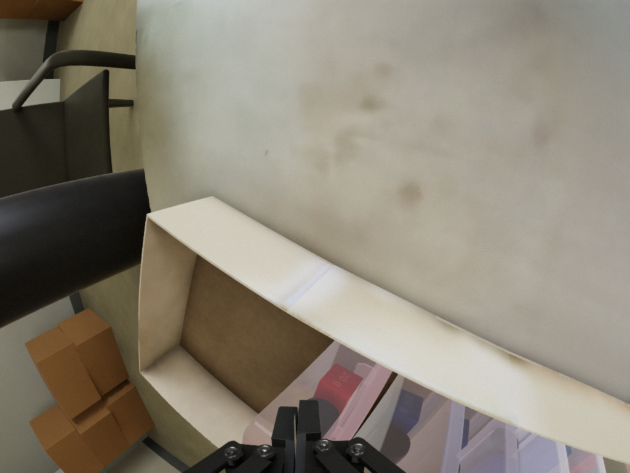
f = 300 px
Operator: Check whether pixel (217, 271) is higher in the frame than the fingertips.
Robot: yes
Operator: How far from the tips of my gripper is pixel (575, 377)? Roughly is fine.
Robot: about 19 cm
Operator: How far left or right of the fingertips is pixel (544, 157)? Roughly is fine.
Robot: right 13 cm
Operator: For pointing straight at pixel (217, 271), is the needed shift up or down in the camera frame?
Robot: up
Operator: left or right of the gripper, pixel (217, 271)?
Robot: left
